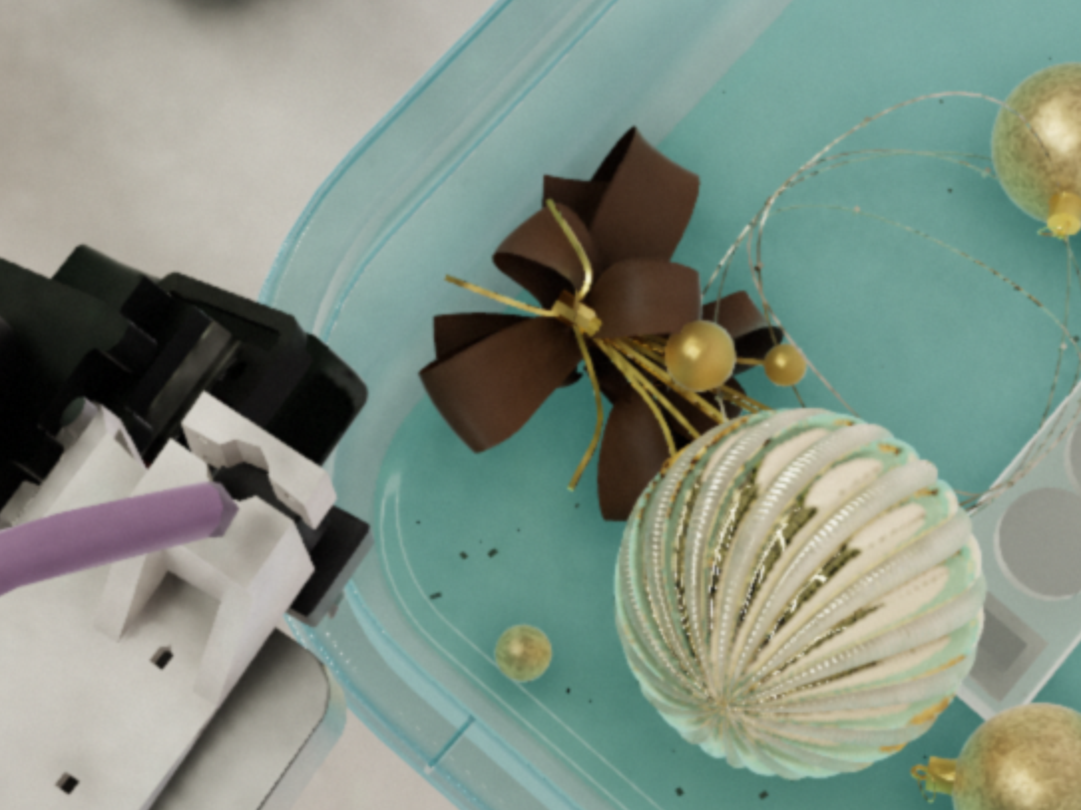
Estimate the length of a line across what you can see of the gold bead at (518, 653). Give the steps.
Actual size: about 1.3 cm
Edges: (493, 653), (551, 653)
Size in pixels = 551 - 493 = 58 px
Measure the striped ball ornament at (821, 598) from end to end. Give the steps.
Actual size: about 7.8 cm
Edges: (619, 548), (979, 638)
Size in pixels = sqrt((979 - 619)^2 + (638 - 548)^2) = 371 px
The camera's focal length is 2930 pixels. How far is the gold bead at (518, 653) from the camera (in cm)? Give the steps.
Depth = focal length * actual size / size in pixels = 2930 * 1.3 / 58 = 65.7 cm
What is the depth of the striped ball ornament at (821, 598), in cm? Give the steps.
Depth = focal length * actual size / size in pixels = 2930 * 7.8 / 371 = 61.6 cm
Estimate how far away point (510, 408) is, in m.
0.645
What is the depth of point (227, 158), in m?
0.684
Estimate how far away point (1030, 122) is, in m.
0.677
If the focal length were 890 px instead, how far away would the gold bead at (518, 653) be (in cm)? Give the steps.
Depth = focal length * actual size / size in pixels = 890 * 1.3 / 58 = 19.9 cm
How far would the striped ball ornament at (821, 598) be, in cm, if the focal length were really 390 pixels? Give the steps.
Depth = focal length * actual size / size in pixels = 390 * 7.8 / 371 = 8.2 cm
